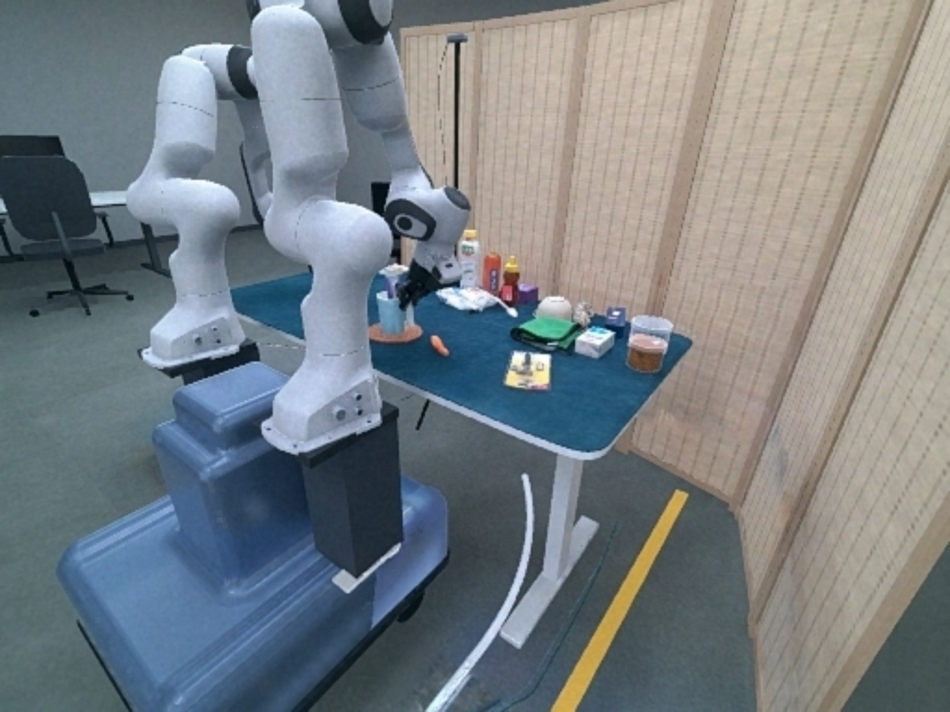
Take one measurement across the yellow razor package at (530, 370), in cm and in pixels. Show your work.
True size ≈ 10.4 cm
Edge pixels: (506, 368), (550, 372)
Size in pixels = √((550 - 506)² + (372 - 368)²) = 44 px
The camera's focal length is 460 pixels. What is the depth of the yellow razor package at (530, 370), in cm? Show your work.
Distance = focal length × true size / size in pixels = 460 × 10.4 / 44 = 108.7 cm
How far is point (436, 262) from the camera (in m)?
1.036
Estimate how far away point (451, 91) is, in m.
2.167
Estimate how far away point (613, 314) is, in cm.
135.4
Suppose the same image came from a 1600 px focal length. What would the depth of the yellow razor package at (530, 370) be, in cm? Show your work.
Distance = focal length × true size / size in pixels = 1600 × 10.4 / 44 = 378.2 cm
